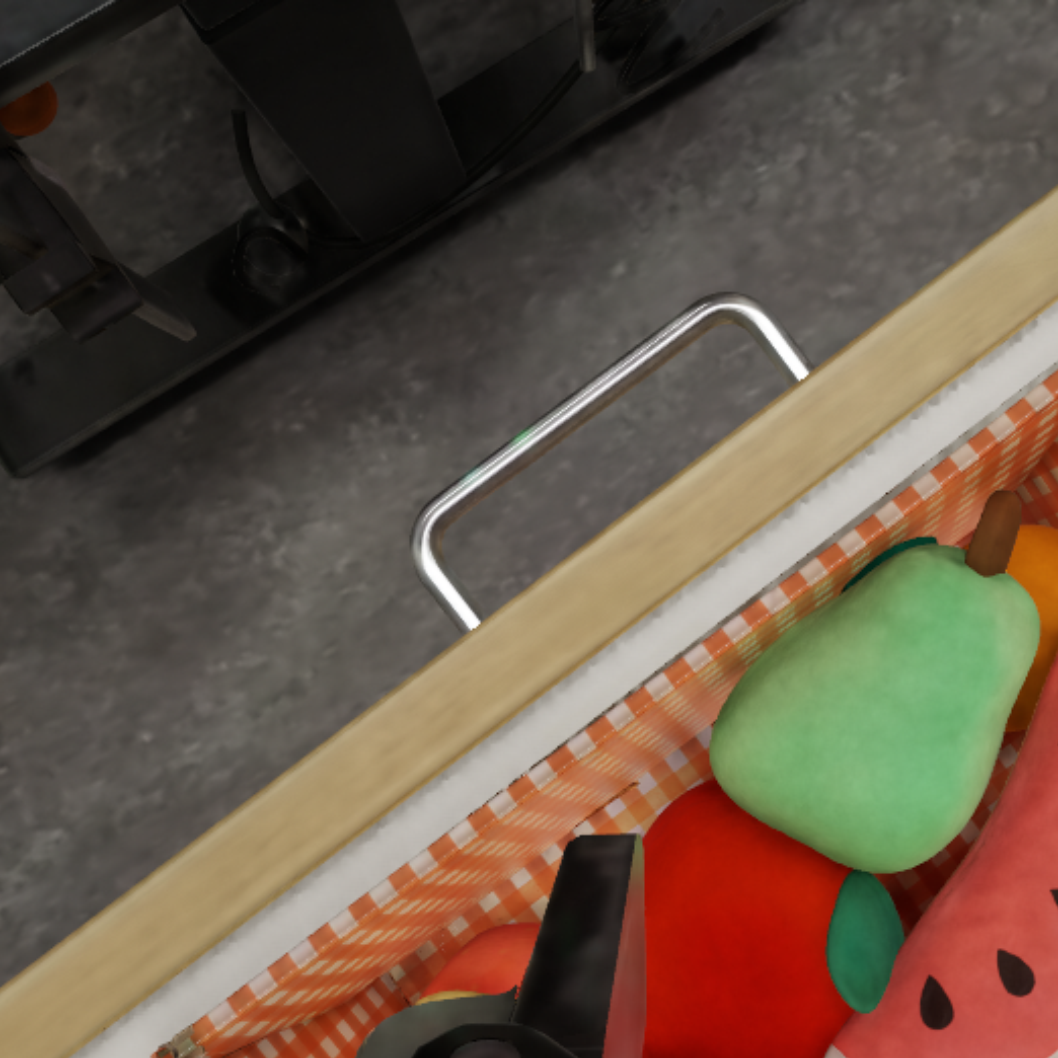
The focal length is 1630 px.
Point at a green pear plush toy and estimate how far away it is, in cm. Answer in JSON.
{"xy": [915, 736], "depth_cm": 36.1}
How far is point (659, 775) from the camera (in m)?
0.44
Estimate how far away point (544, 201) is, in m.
1.16
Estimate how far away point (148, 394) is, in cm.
105.6
